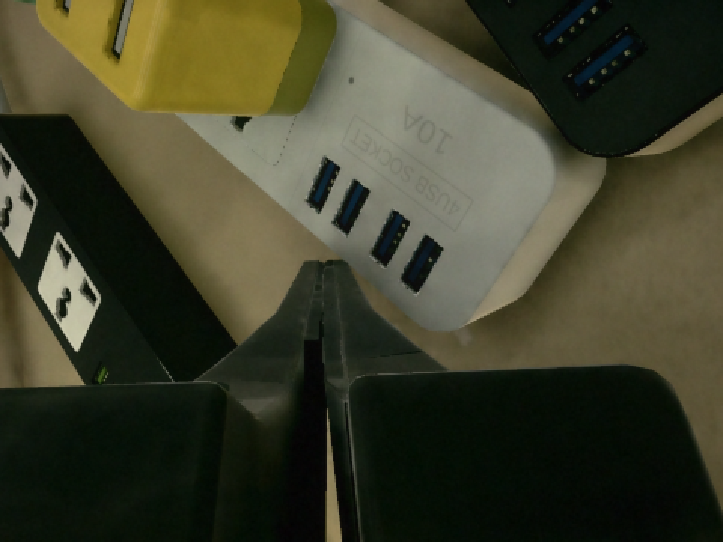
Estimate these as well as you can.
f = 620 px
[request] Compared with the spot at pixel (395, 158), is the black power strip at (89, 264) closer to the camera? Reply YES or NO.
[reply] NO
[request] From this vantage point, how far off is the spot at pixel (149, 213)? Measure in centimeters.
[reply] 24.1 centimeters
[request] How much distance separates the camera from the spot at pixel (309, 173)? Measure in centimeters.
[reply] 14.8 centimeters
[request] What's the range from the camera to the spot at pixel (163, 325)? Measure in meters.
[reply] 0.211 meters
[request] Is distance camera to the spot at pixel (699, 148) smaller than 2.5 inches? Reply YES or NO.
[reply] NO
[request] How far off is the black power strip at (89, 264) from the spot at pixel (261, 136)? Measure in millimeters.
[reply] 98 millimeters
